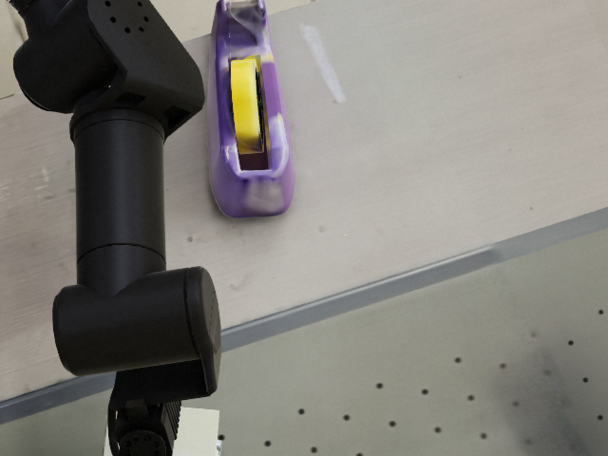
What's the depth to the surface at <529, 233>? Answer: Estimated at 7.8 ft.
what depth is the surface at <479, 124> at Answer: Estimated at 7.9 ft.
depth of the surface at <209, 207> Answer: About 7.8 ft.
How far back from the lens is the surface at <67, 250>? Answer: The depth is 7.7 ft.
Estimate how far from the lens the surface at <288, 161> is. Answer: Close to 7.5 ft.
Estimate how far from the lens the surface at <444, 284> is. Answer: 7.7 ft from the camera.
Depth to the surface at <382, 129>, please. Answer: The surface at <382, 129> sits about 7.9 ft away.
